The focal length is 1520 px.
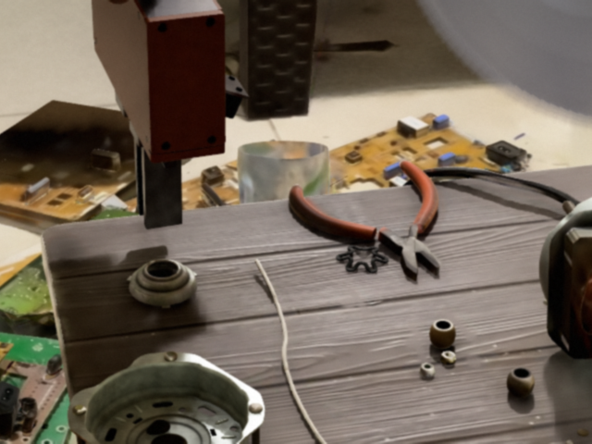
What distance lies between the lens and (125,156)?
1.874 metres

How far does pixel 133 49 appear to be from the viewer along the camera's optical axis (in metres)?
0.861

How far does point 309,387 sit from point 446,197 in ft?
0.765

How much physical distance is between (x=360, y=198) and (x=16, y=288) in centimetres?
67.9

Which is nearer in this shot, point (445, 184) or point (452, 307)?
point (452, 307)

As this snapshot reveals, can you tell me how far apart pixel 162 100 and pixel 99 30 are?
0.447ft

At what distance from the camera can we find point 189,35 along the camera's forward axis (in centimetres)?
82.7

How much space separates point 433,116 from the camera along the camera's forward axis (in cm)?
201.7

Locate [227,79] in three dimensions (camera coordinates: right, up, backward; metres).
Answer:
(-0.043, 0.089, -0.947)

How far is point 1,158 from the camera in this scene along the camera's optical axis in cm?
187.4

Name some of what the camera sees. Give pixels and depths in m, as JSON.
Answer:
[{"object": "silver motor", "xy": [590, 320], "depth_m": 0.833}, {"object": "cable", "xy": [447, 169], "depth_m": 1.053}, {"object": "black star shaped ring", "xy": [374, 250], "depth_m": 0.976}, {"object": "red handled cutting pliers", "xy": [407, 247], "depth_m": 0.969}, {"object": "scorched circuit board", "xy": [38, 171], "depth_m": 1.844}, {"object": "grey motor end cover", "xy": [164, 379], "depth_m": 0.832}]

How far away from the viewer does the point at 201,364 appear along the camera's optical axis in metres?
0.825

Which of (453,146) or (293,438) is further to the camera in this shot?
(453,146)

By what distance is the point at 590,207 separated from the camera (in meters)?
0.860

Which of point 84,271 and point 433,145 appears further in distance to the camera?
point 433,145

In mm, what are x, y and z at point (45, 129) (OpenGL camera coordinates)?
(-318, 118, -1939)

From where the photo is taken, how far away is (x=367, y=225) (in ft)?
3.306

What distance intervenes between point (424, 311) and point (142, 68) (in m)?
0.228
